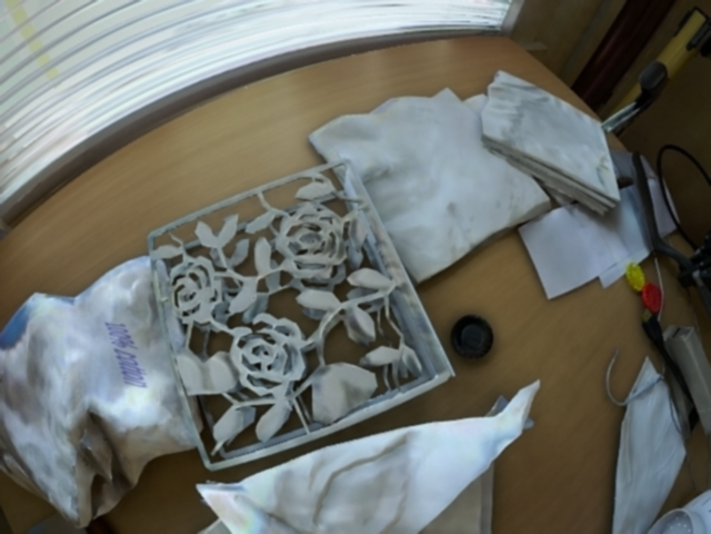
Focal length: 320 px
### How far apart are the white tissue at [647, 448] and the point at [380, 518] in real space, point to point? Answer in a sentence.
The distance from the white tissue at [647, 448] to the point at [380, 518] is 0.279 meters.

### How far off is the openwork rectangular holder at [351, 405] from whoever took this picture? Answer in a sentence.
Looking through the camera, the openwork rectangular holder at [351, 405] is about 0.155 meters away.

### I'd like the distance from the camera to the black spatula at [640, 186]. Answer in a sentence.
The black spatula at [640, 186] has a depth from the camera of 0.254 meters.

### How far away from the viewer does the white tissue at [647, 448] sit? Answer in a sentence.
The z-distance from the camera to the white tissue at [647, 448] is 0.176 meters.

